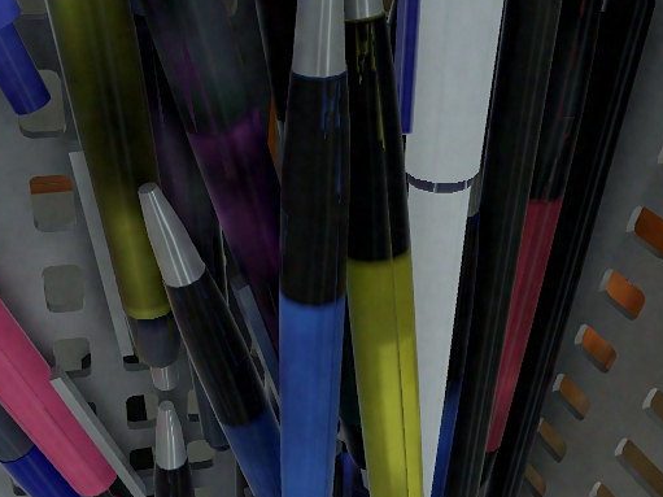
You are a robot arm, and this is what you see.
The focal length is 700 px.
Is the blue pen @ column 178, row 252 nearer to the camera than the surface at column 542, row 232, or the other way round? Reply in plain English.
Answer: Between the surface at column 542, row 232 and the blue pen @ column 178, row 252, the one closer to the camera is the blue pen @ column 178, row 252.
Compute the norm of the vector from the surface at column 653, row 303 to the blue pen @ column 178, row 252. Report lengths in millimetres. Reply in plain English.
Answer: The straight-line distance between the surface at column 653, row 303 and the blue pen @ column 178, row 252 is 88 millimetres.
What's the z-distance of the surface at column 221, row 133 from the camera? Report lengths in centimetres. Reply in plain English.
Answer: The surface at column 221, row 133 lies at roughly 9.7 centimetres from the camera.
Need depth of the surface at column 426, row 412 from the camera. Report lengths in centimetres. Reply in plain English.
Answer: The depth of the surface at column 426, row 412 is 13.7 centimetres.
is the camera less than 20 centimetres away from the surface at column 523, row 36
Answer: Yes
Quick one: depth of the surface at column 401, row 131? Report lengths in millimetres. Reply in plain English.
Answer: Measured from the camera, the surface at column 401, row 131 is 106 millimetres away.
